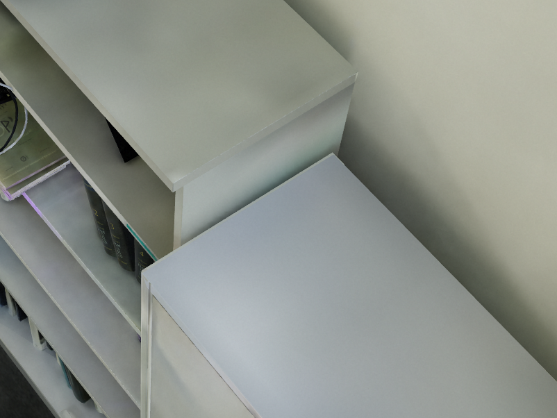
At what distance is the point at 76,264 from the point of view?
9.656 ft

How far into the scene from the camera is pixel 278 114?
1.764 m

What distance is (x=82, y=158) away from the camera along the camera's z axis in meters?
2.184

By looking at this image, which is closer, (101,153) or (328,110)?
(328,110)

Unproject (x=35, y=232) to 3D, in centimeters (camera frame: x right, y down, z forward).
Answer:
(-63.0, 6.2, 298.1)

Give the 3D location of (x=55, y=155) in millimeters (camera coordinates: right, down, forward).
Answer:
(-502, -120, 2594)

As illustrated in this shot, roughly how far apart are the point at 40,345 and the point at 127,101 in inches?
77.30

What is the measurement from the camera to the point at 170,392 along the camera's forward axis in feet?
6.551

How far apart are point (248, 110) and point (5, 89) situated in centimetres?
87.5

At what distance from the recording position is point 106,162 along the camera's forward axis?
2.185m

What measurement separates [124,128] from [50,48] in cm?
19.6

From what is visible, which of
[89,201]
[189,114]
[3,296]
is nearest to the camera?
[189,114]

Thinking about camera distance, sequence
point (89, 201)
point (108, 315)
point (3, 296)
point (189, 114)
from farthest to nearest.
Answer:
1. point (3, 296)
2. point (108, 315)
3. point (89, 201)
4. point (189, 114)

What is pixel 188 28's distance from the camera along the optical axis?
6.040 ft

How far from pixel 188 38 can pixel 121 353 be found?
119.5 centimetres

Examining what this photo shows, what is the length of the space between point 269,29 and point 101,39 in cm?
27.1

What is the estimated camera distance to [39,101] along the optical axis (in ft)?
7.372

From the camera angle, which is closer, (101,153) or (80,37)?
(80,37)

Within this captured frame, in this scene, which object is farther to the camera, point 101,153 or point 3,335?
point 3,335

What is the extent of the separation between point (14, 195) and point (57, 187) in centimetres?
10.1

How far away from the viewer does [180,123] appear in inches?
68.34

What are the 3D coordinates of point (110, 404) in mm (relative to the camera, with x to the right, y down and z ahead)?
(-453, 526, 3101)

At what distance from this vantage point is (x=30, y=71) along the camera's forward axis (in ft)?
7.495
